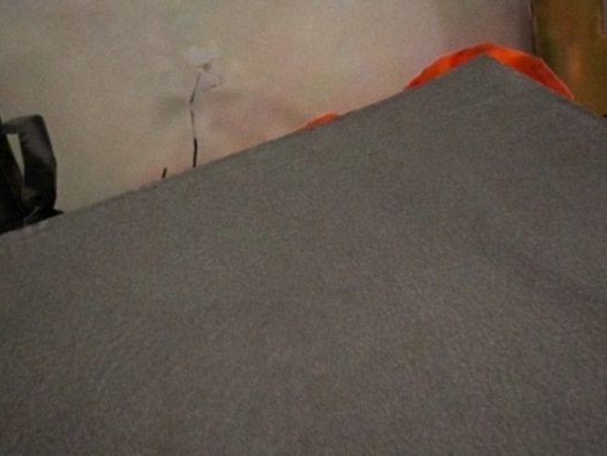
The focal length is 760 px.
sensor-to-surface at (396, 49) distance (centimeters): 202
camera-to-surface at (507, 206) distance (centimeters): 53
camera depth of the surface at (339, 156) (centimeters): 67
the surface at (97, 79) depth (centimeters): 184
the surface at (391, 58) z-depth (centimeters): 203
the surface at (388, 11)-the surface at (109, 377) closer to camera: surface at (109, 377)
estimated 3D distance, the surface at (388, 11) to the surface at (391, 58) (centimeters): 12
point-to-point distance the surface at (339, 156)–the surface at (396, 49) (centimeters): 143
